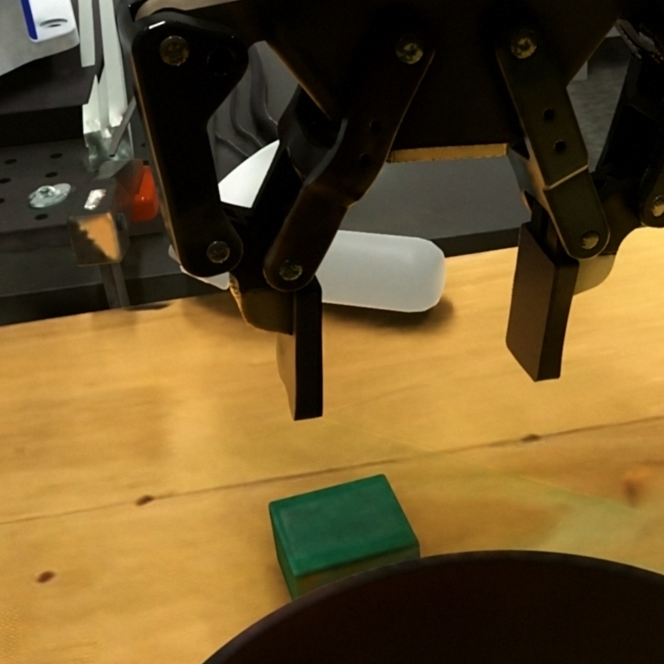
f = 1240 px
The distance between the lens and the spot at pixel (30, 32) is 27.6 in.
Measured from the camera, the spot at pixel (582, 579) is 11.9 in away.
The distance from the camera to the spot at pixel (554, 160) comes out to 11.1 in.
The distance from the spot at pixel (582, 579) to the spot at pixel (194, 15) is 6.4 in.
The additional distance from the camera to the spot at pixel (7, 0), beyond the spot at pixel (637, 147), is 14.5 in.
